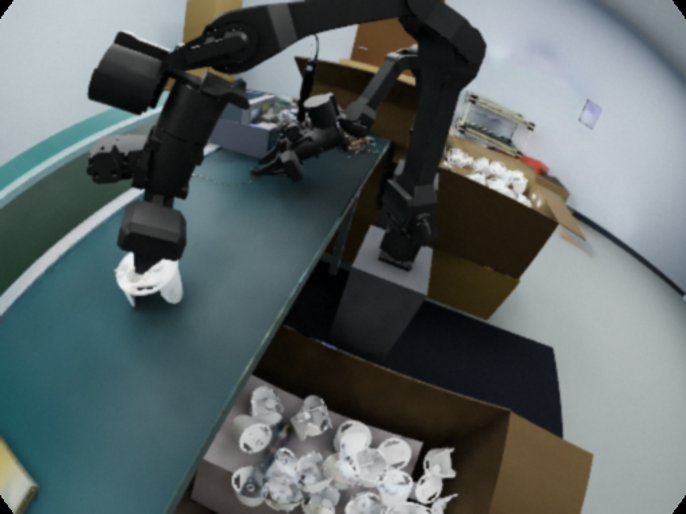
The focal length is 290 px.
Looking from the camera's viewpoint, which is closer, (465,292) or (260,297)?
(260,297)

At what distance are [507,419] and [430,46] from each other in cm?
74.4

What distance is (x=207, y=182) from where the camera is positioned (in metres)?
0.589

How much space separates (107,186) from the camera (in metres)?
0.507

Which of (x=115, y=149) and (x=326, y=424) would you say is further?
(x=326, y=424)

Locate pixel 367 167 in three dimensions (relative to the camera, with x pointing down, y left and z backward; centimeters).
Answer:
(-25.7, -7.1, -80.2)

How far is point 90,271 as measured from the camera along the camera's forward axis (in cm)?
34.8

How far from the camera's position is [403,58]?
0.526 m

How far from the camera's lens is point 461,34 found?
0.727 ft

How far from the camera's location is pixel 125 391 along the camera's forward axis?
249 mm

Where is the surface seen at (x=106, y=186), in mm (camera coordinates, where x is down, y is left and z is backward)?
(-166, 560, -506)

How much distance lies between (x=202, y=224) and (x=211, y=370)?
28.7 centimetres

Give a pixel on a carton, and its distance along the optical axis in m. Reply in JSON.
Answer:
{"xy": [477, 288], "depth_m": 1.365}

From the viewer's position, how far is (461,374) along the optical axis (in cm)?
119.1

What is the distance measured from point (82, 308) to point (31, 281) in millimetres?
144

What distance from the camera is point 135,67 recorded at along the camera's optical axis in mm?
152

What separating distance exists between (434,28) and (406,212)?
9.99 inches

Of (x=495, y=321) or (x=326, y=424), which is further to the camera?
(x=495, y=321)
